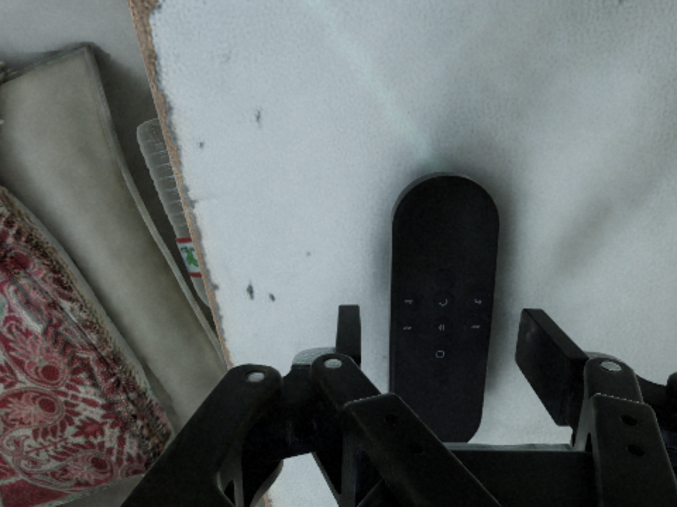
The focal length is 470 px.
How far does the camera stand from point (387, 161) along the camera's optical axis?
16.0 centimetres

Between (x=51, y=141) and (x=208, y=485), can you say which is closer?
(x=208, y=485)

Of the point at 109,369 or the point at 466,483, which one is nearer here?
the point at 466,483

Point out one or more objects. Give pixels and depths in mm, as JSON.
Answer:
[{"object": "black remote", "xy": [425, 234], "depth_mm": 154}, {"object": "beige cushion", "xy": [75, 127], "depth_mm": 381}]

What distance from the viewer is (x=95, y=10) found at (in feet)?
1.194

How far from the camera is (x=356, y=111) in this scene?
0.155 meters

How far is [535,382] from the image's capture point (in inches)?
5.84

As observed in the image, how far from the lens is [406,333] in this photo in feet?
0.545

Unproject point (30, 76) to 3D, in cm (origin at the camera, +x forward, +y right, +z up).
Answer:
(38.1, -23.9, 13.8)

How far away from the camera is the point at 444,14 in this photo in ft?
0.475

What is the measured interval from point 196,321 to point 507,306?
324 mm

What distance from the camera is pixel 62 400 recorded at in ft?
1.332

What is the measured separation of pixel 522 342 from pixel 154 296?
33.7cm

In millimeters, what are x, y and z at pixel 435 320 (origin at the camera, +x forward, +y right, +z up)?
(165, 34, -24)

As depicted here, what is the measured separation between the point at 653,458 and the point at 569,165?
107 millimetres

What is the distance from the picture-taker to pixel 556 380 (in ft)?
0.438

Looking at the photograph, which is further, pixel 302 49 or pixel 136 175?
pixel 136 175

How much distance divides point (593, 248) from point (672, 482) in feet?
0.362
